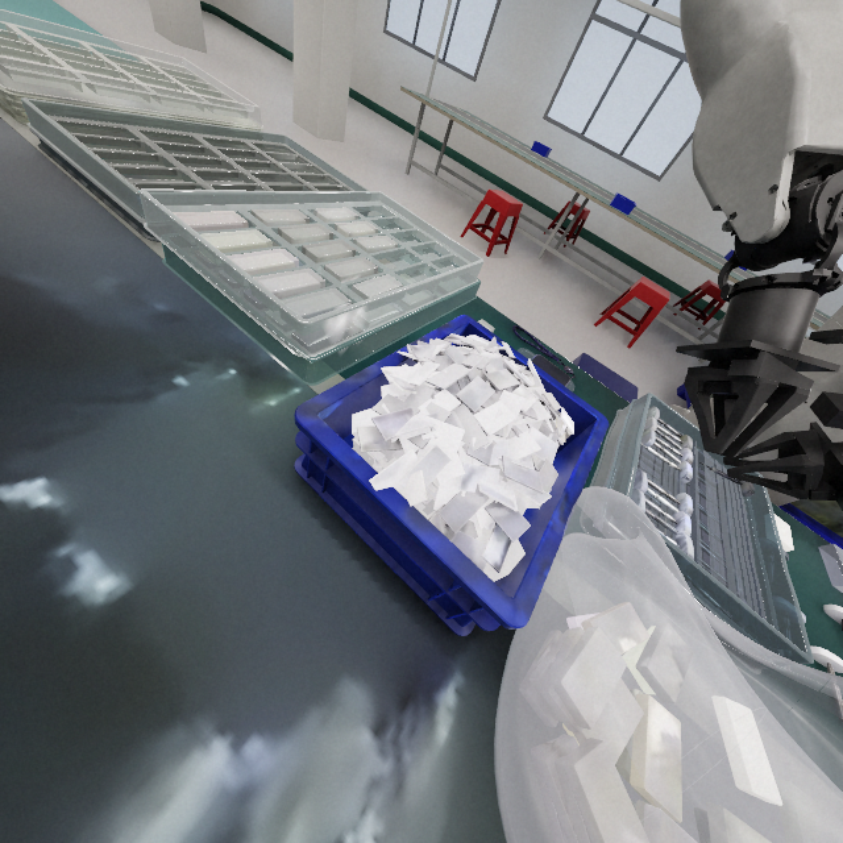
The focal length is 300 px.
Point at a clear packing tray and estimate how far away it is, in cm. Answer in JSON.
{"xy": [427, 257], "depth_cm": 58.2}
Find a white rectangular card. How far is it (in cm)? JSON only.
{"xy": [498, 534], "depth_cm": 23.5}
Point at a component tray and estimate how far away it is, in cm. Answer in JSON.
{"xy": [602, 469], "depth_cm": 42.3}
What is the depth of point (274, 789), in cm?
17.1
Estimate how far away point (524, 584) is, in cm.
19.9
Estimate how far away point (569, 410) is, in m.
0.37
